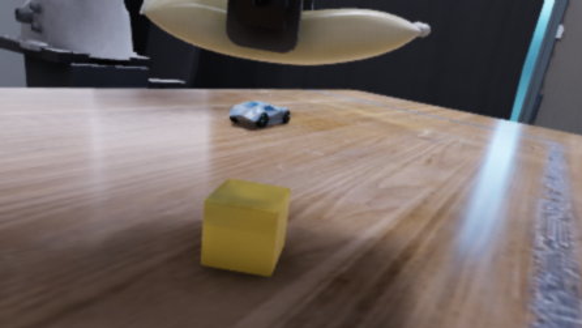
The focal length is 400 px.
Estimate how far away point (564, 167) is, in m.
0.423
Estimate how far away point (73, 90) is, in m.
0.413
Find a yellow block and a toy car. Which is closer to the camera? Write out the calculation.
Yellow block: at (253, 230), depth ≈ 13.3 cm
Toy car: at (249, 115), depth ≈ 36.4 cm
Comparison: 13.3 < 36.4
Closer to the camera: yellow block
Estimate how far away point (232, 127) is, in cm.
36.2
